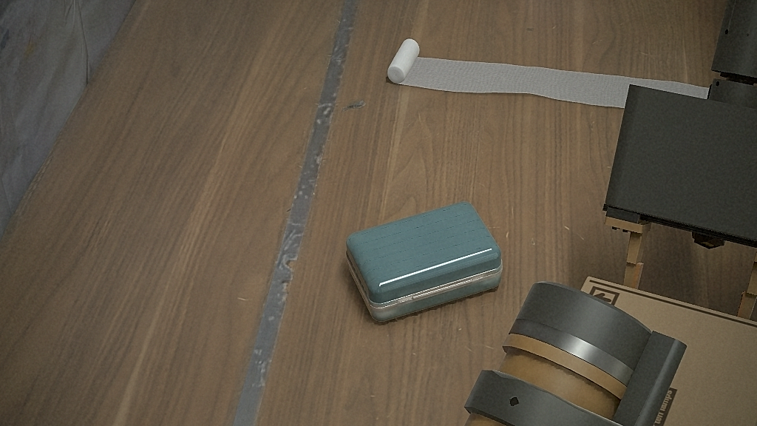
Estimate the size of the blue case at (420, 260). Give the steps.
Physical span: about 12.0 cm
Edge pixels: (354, 281), (494, 238)
Span in pixels = sqrt((494 - 354)^2 + (281 - 238)^2) = 146 px
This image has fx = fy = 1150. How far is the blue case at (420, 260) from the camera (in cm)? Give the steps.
Depth = focal length * physical span / span in pixels = 1150 * 12.0 / 146 = 94.5 cm
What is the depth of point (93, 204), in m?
1.088
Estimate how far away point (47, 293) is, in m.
1.002
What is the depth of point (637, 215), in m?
0.814
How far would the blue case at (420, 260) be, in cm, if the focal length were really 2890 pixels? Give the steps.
Depth = focal length * physical span / span in pixels = 2890 * 12.0 / 146 = 237.5 cm
